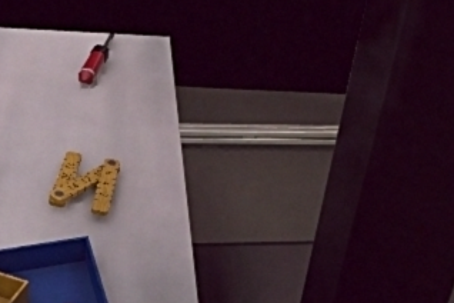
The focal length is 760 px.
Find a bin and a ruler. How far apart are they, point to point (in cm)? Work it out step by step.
Bin: pixel (9, 295), depth: about 70.0 cm
Ruler: pixel (90, 179), depth: about 86.3 cm
Gap across the image: about 9.9 cm
Depth gap = 86.3 - 70.0 = 16.3 cm
Total distance = sqrt(gap across the image^2 + depth gap^2) = sqrt(9.9^2 + 16.3^2) = 19.1 cm
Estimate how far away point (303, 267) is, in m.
1.39
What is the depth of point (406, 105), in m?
0.89
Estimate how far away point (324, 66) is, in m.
2.34
